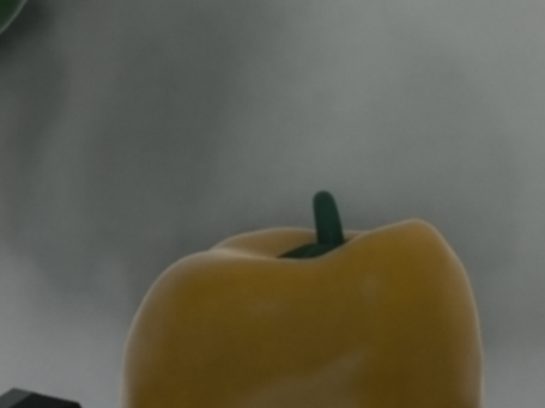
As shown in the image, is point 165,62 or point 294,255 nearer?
point 294,255

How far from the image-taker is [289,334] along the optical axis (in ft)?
0.210

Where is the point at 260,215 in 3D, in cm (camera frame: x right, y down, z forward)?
(-0.3, 0.3, 13.4)

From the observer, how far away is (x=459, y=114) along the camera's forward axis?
0.429 ft

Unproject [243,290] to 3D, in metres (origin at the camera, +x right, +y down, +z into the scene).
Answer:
(-0.004, 0.012, 0.067)

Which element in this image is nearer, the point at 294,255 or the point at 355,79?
the point at 294,255

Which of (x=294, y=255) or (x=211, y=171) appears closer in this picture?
(x=294, y=255)

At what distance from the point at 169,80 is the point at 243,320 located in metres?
0.093

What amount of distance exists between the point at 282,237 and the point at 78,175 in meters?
0.074

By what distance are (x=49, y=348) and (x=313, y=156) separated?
105 mm

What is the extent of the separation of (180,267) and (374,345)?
0.115ft

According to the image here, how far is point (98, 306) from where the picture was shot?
0.450ft

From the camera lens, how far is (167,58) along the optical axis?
0.137 metres

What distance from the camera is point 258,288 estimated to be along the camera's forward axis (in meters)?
0.067

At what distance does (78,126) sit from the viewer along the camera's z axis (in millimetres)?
138

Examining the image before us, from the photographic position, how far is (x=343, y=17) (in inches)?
5.25

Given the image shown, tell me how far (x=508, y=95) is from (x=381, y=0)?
49 mm

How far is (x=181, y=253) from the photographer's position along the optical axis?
13.6 centimetres

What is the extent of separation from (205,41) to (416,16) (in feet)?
0.213

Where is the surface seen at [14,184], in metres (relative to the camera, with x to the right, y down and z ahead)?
(-0.085, -0.006, 0.140)

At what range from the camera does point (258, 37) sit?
5.31 inches
